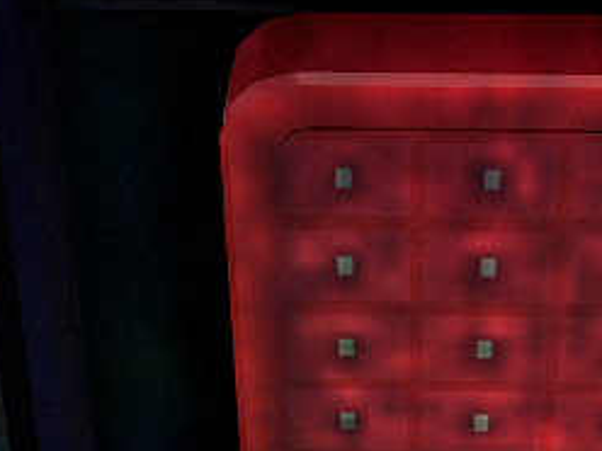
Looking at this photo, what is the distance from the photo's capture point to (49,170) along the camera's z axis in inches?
7.23

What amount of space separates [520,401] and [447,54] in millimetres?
40

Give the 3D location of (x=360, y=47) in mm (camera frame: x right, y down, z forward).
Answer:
(6, -17, 166)

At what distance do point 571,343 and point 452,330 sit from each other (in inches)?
0.47

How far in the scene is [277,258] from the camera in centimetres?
17.5

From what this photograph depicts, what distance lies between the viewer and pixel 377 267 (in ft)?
0.571

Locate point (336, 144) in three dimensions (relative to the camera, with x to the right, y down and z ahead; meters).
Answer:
(0.003, -0.008, 0.165)

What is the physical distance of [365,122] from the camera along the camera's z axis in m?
0.164

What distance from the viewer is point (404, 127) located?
0.540ft

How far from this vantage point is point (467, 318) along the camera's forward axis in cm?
17.7

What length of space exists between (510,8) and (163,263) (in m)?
0.050

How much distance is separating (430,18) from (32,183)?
4.2 cm

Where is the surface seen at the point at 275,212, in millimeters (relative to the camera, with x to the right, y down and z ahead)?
(-2, -1, 171)

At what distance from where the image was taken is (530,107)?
0.162m

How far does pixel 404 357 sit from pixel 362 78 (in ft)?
0.108

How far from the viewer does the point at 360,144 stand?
16.5 centimetres

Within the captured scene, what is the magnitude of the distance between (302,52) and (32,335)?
0.044 meters

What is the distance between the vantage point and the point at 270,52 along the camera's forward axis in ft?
0.547
